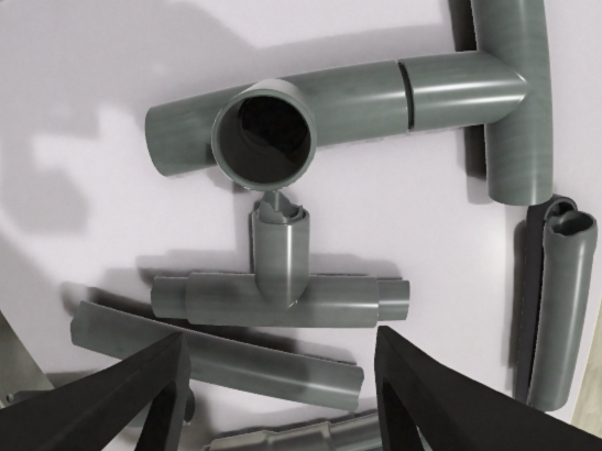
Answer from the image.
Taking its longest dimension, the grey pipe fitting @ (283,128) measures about 101 millimeters.
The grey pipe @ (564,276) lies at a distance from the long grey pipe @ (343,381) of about 126 millimeters.
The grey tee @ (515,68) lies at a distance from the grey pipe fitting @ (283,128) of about 101 millimeters.
